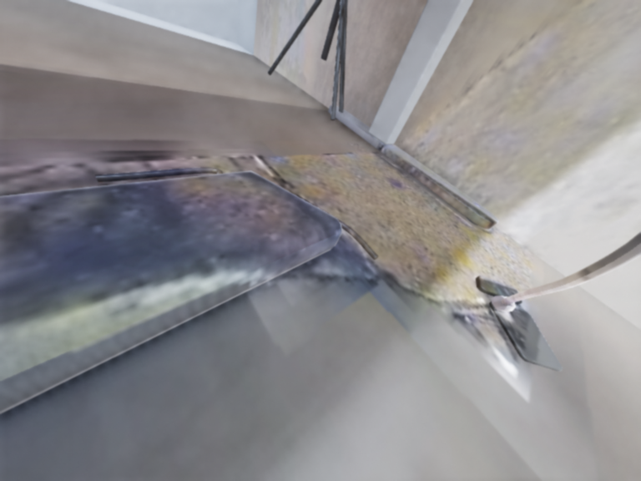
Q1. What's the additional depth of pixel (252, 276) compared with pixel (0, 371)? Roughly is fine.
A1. about 0.08 m

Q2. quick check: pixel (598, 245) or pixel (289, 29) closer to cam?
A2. pixel (598, 245)

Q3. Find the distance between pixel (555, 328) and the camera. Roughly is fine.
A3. about 0.32 m

